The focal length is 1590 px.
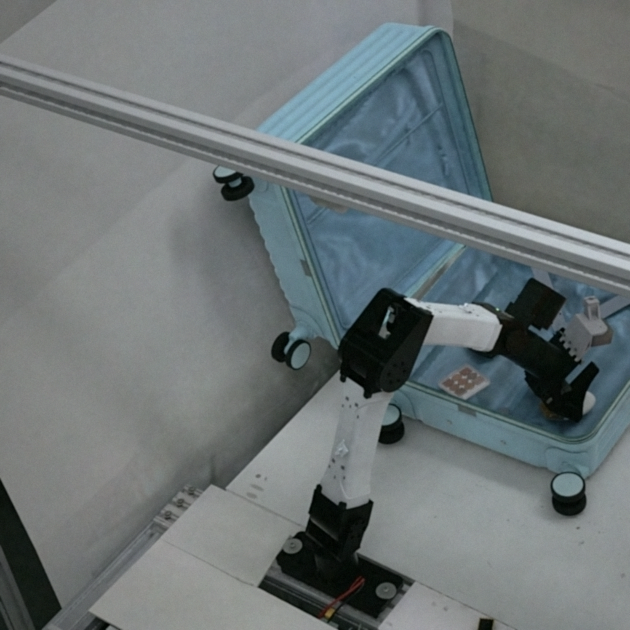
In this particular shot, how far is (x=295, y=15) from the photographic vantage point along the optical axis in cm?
264.1

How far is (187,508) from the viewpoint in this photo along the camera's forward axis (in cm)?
259.1

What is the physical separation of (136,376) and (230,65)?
524 mm

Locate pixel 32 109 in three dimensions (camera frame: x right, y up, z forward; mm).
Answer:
(-396, 288, 2226)

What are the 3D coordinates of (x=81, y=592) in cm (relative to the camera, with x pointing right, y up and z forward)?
(-37.1, -44.0, 251.9)

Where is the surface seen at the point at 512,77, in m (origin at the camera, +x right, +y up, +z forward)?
(0.336, 0.404, 2.693)

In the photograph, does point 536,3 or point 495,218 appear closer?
point 495,218

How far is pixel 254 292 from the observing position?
2670 mm

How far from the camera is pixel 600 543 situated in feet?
7.861

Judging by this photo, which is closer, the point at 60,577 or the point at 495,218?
the point at 495,218

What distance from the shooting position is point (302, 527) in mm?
2507

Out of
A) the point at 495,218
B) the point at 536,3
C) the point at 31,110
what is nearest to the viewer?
the point at 495,218

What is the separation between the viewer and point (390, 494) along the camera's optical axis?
8.311ft

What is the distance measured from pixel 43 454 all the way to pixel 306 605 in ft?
2.028

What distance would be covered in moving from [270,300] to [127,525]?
1.469 ft

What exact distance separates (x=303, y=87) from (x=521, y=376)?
2.011ft

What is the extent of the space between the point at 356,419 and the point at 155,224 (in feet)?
1.605

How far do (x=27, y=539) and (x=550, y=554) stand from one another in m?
1.600

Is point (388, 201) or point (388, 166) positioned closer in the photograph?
point (388, 201)

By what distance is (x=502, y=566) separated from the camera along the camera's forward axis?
2390 mm

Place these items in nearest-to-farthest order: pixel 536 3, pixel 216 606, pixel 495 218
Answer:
pixel 495 218 < pixel 216 606 < pixel 536 3

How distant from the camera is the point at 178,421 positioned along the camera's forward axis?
2.605 m

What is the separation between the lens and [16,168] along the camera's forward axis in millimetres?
2227
